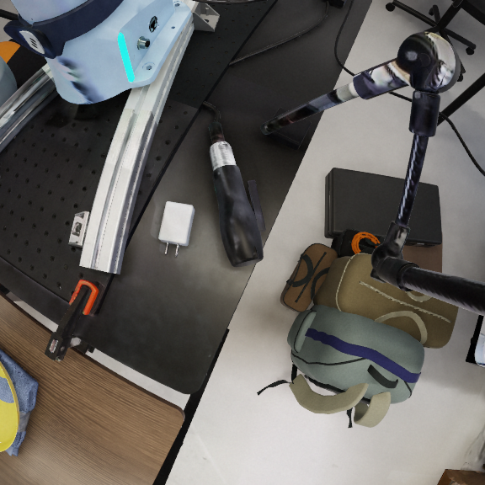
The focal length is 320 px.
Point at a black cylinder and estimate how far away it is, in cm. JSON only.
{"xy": [239, 243], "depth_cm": 34.1}
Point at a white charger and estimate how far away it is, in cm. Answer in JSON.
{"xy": [173, 216], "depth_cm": 36.2}
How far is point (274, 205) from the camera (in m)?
0.401
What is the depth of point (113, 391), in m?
0.369
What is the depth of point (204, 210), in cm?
39.0
